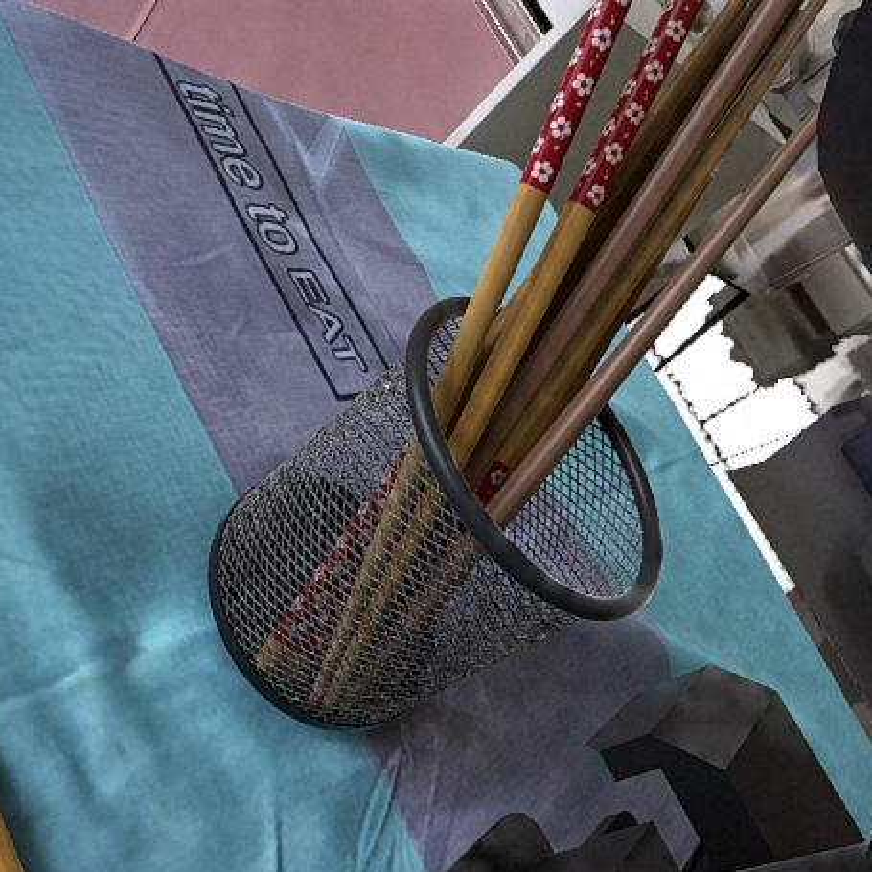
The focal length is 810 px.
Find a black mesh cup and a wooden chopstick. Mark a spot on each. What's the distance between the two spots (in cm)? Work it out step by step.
Black mesh cup: at (301, 520), depth ≈ 26.9 cm
Wooden chopstick: at (2, 871), depth ≈ 16.0 cm
Difference in the image plane ≈ 7.2 cm
Depth difference = 26.9 − 16.0 = 10.9 cm
Distance = √(difference in the image plane² + depth difference²) = √(7.2² + 10.9²) = 13.1 cm
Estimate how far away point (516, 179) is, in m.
0.581
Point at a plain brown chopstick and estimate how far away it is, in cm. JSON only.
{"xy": [583, 405], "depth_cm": 22.6}
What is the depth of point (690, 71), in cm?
21.5
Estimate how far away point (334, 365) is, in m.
0.327
